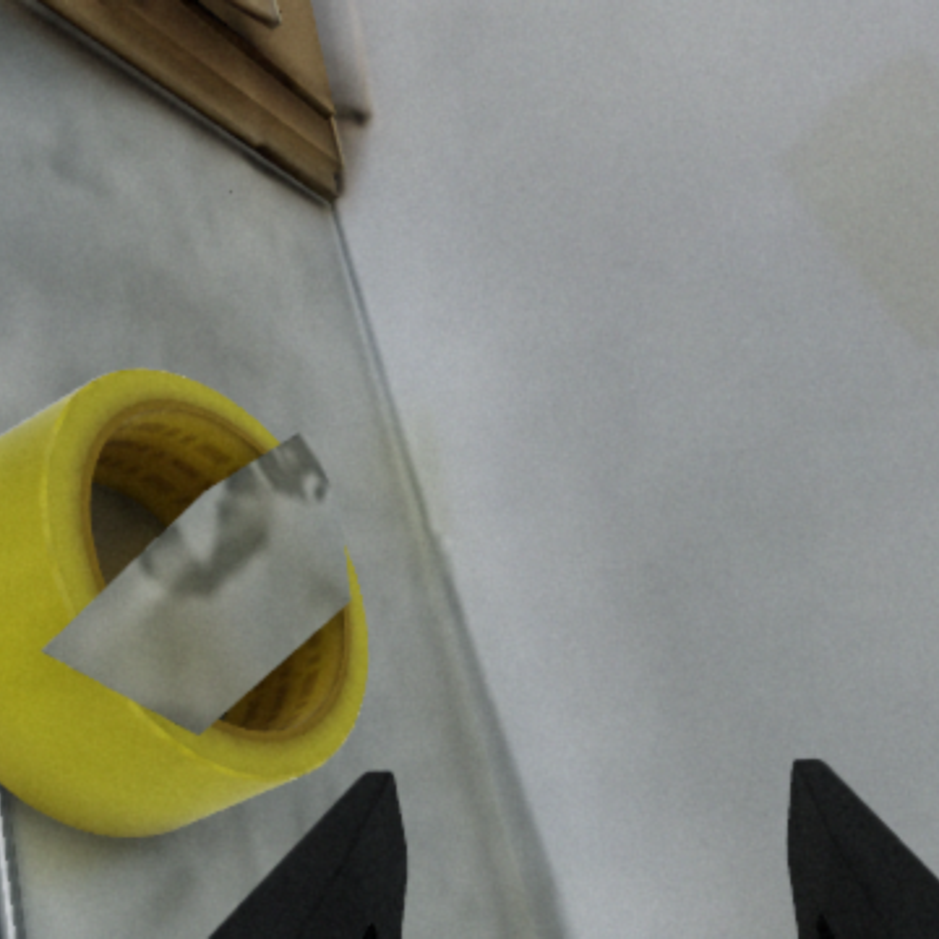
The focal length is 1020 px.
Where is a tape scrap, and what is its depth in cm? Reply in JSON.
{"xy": [157, 653], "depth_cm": 19.1}
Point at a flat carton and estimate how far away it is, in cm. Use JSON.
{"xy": [243, 76], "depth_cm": 39.8}
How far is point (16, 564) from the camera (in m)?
0.182
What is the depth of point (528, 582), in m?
0.368
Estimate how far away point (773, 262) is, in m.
0.346
